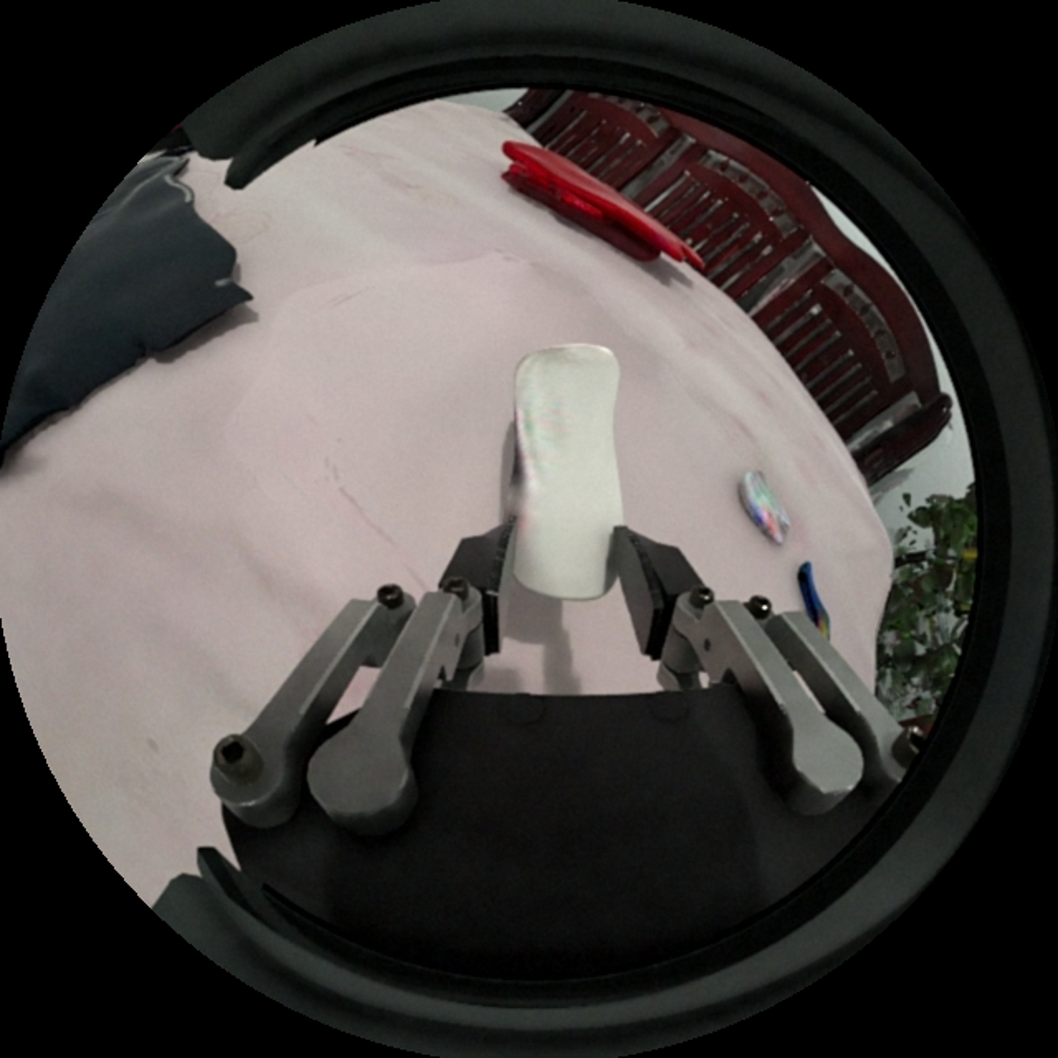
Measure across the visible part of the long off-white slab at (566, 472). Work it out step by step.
Physical size ≈ 4.4 cm
Edges: (512, 472), (617, 472)
Size in the image = 617 - 512 = 105 px
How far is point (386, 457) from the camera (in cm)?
21.2
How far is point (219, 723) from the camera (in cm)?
11.7
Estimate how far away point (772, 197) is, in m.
0.602
